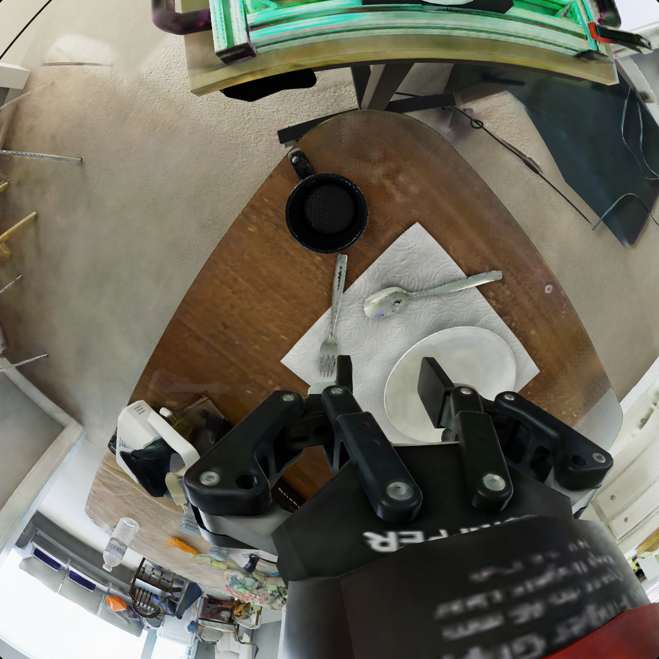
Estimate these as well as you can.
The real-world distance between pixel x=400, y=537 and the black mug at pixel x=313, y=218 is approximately 38 cm.
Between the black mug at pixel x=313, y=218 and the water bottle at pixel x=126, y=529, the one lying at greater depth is the water bottle.
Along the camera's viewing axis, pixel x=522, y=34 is 21 cm out.
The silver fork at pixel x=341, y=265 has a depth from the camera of 42 cm.
